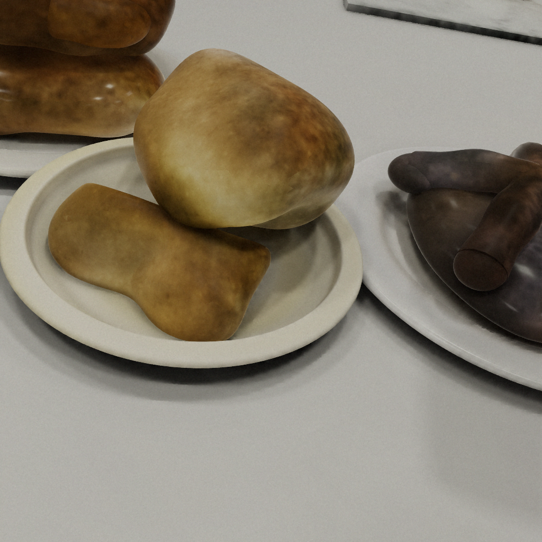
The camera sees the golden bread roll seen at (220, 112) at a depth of 21.3 cm.
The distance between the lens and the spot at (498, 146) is 40.6 cm.
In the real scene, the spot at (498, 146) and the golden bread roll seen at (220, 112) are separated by 25.9 cm, point to point.
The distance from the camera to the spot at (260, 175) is 20.1 cm.
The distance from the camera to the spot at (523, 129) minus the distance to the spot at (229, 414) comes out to 23.3 cm.
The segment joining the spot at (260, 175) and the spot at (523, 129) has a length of 30.7 cm.
